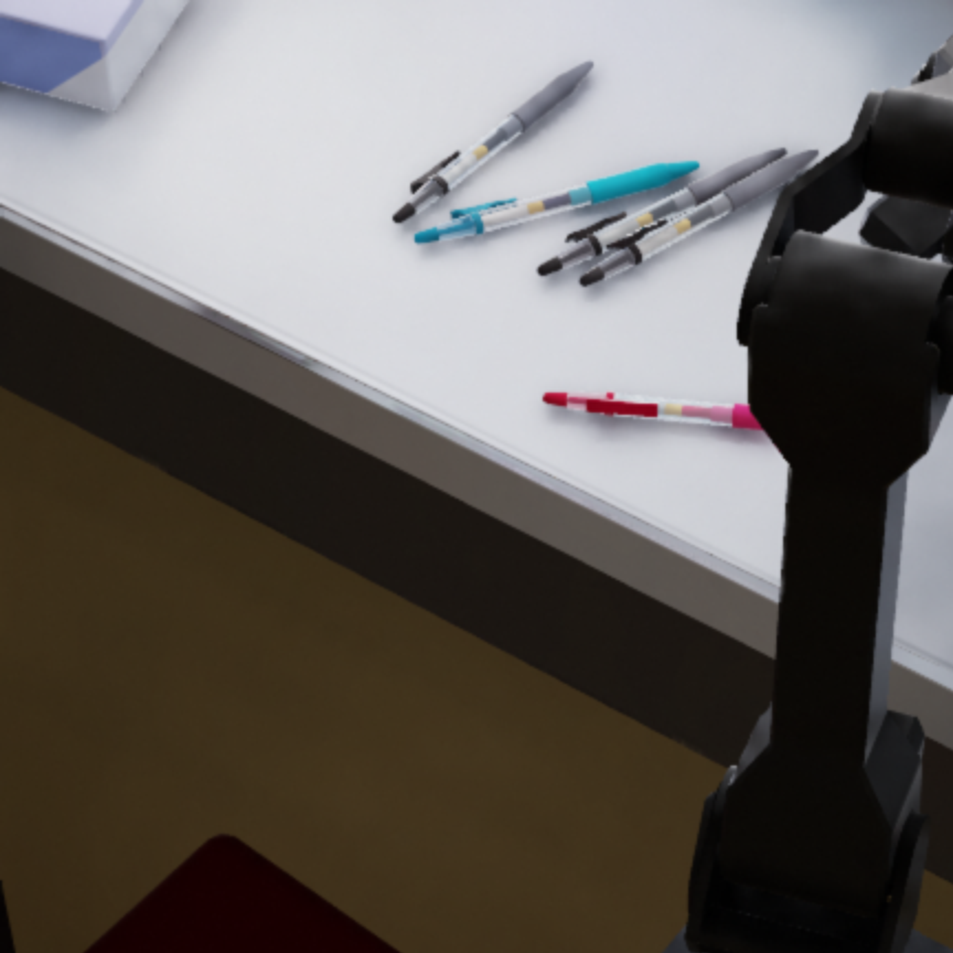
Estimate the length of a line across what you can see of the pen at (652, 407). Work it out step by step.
Real size ≈ 9.0 cm
Endpoints: (543, 396), (732, 416)
Size in the image = √((732 - 543)² + (416 - 396)²) = 190 px
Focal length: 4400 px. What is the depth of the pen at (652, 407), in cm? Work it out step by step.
Depth = focal length · real size / size in the image = 4400 · 9.0 / 190 = 208.4 cm
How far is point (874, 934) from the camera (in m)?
1.780
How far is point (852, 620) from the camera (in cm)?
166.3
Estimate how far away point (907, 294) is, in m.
1.564
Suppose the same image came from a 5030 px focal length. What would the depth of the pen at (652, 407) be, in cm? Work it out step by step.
Depth = focal length · real size / size in the image = 5030 · 9.0 / 190 = 238.3 cm
